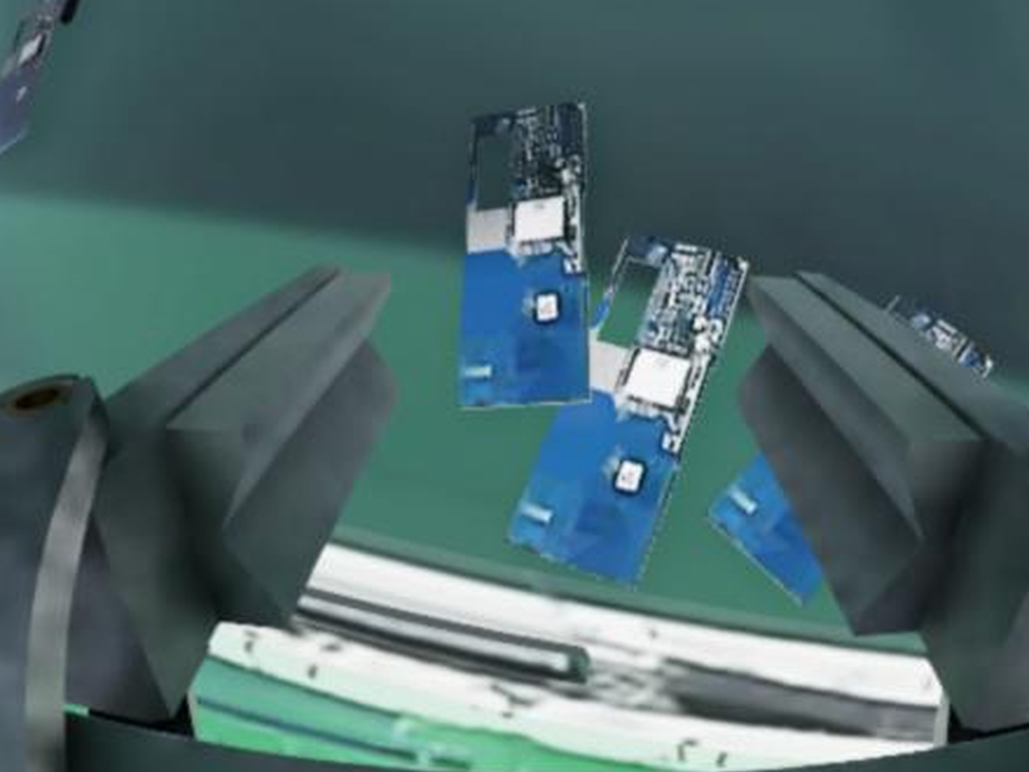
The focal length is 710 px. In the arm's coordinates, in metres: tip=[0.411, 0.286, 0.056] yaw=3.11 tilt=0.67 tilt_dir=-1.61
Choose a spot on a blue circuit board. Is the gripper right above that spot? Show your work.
Blue circuit board: pixel (527, 316)
Going straight down, the gripper lands at: (560, 437)
Offset right in the image ≈ -0.010 m
Offset up in the image ≈ 0.034 m
Image right, in the arm's axes = (cos(yaw), sin(yaw)) = (cos(3.11), sin(3.11)) = (-1.000, 0.032)
Image up, in the arm's axes = (-sin(yaw), cos(yaw)) = (-0.032, -1.000)
Move = offset right * image right + offset up * image up = -0.010 * (-1.000, 0.032) + 0.034 * (-0.032, -1.000) = (0.009, -0.034) m
Goal = tip + move = (0.411, 0.286) + (0.009, -0.034) = (0.420, 0.252) m
Distance to move = sqrt(0.009^2 + (-0.034)^2) = 0.035 m
Lined up (within 0.02 m)? 0.035 >= 0.02, so no
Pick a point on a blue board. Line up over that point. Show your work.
Blue board: pixel (1, 132)
Going straight down, the gripper lands at: (560, 437)
Offset right in the image ≈ -0.235 m
Offset up in the image ≈ 0.122 m
Image right, in the arm's axes = (cos(yaw), sin(yaw)) = (cos(3.11), sin(3.11)) = (-1.000, 0.032)
Image up, in the arm's axes = (-sin(yaw), cos(yaw)) = (-0.032, -1.000)
Move = offset right * image right + offset up * image up = -0.235 * (-1.000, 0.032) + 0.122 * (-0.032, -1.000) = (0.231, -0.130) m
Goal = tip + move = (0.411, 0.286) + (0.231, -0.130) = (0.642, 0.156) m
Distance to move = sqrt(0.231^2 + (-0.130)^2) = 0.265 m
Lined up before the move (within 0.02 m)? 0.265 >= 0.02, so no
